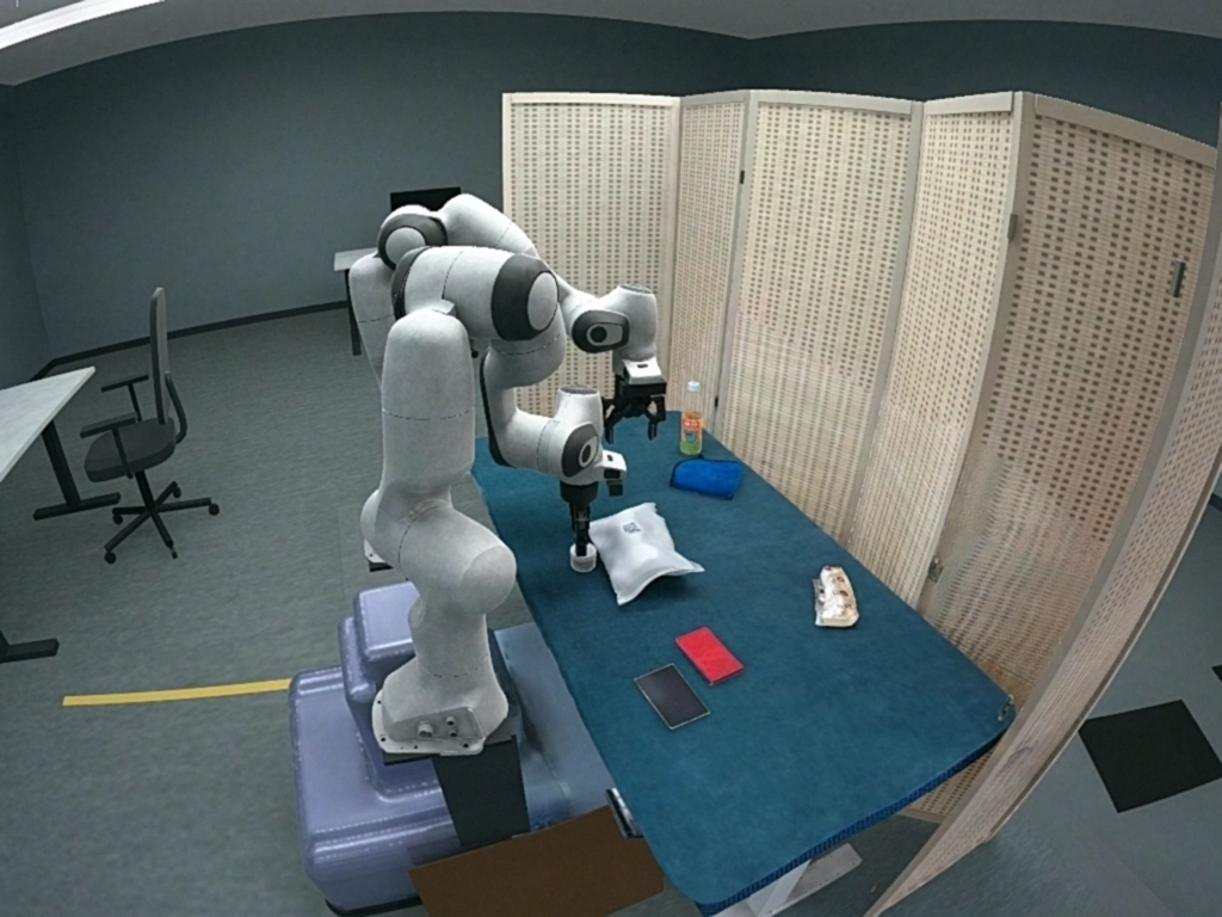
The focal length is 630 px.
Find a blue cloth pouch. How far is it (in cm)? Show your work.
Pixel: (717, 472)
Endpoints: (673, 469), (739, 480)
Apparent size = √((739 - 673)² + (480 - 469)²) = 67 px
True size ≈ 17.5 cm
Distance = focal length · true size / apparent size = 630 · 17.5 / 67 = 164.6 cm
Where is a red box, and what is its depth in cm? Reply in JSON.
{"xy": [710, 656], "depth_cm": 106.0}
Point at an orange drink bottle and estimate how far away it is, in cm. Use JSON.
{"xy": [690, 418], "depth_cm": 168.2}
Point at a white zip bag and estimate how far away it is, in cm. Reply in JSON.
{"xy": [648, 518], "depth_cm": 131.9}
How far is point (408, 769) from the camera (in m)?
1.146
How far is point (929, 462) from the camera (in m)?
1.179
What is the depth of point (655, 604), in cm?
119.5
